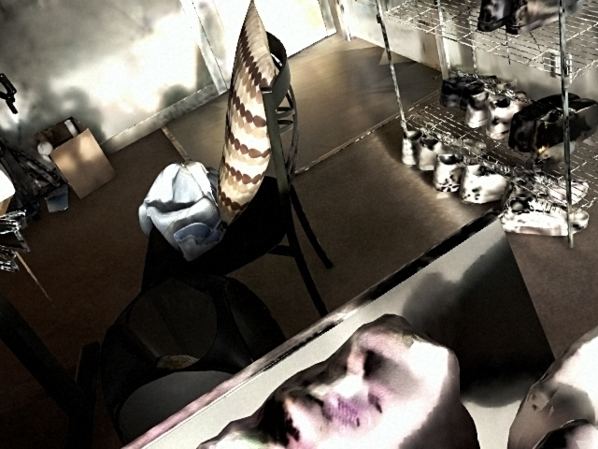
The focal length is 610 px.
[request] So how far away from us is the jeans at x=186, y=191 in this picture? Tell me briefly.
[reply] 1.70 meters.
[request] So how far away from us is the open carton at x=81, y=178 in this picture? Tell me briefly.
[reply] 3.18 meters.
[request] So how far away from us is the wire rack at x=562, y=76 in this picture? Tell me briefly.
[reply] 1.59 meters.
